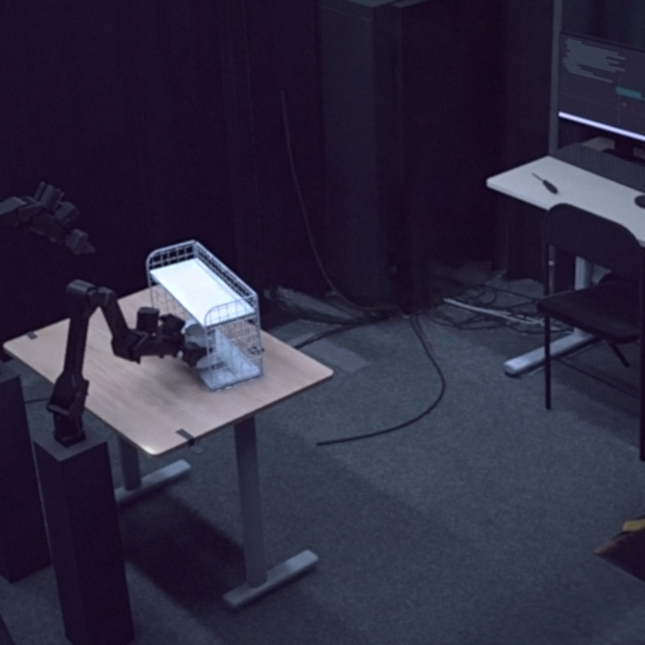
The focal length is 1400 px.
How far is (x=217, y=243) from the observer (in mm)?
5714

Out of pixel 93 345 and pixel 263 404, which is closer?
pixel 263 404

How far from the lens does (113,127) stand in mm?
5184

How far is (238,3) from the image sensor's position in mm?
5038

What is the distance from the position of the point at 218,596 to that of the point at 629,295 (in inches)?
65.94

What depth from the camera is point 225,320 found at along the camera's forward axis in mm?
3704

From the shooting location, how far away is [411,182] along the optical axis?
5.257 m

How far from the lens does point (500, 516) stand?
4.335 m

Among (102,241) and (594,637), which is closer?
(594,637)

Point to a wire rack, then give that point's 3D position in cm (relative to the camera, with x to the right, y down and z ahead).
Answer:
(196,277), at (-35.5, -12.6, 393.3)

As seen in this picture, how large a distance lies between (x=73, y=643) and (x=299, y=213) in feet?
7.283

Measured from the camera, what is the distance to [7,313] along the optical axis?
5.268 metres

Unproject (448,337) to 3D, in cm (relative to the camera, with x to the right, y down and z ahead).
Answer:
(48.3, 5.6, 535.9)

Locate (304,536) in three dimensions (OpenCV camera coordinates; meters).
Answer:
(-0.055, 0.654, 4.289)

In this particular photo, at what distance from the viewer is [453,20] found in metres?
5.102

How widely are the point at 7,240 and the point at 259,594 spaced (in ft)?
5.996

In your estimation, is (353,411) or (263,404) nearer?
(263,404)

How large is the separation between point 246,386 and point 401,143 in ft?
5.518
